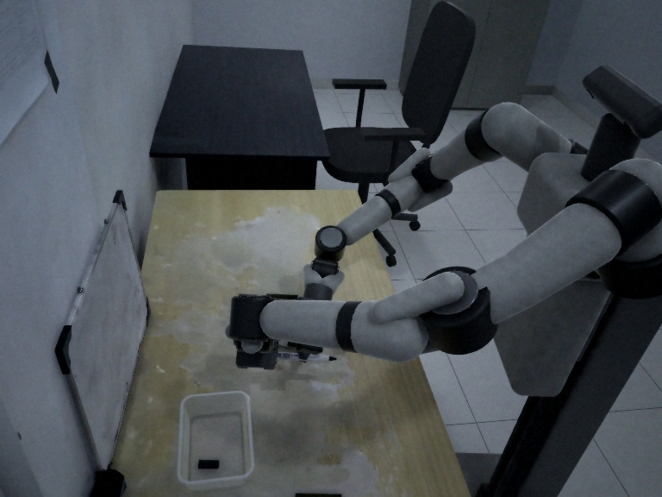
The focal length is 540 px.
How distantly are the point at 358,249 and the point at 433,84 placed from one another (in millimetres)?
1243

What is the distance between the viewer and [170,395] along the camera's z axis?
1.016m

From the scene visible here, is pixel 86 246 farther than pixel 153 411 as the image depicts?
No

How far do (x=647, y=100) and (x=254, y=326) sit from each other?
0.582 m

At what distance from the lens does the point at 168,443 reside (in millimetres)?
936

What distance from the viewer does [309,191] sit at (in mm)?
1666

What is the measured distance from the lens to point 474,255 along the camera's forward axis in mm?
2761

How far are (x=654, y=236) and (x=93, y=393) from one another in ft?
2.609

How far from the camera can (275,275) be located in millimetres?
1326

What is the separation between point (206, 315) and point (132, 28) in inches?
34.29

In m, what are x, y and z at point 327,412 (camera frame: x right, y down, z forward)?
(-0.006, 0.305, 1.016)

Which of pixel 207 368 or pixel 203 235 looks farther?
pixel 203 235

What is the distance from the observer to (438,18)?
2383 mm

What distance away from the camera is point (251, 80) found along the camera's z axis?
2.385 meters

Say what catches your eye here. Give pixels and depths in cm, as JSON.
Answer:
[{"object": "whiteboard", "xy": [110, 305], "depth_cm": 92.0}, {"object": "white marker", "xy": [321, 358], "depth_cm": 99.9}, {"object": "translucent plastic container", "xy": [218, 429], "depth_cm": 96.5}]

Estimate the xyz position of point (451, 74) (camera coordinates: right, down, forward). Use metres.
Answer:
(0.494, -0.713, 2.232)

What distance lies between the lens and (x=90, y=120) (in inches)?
41.20

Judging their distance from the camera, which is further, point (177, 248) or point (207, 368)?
point (177, 248)
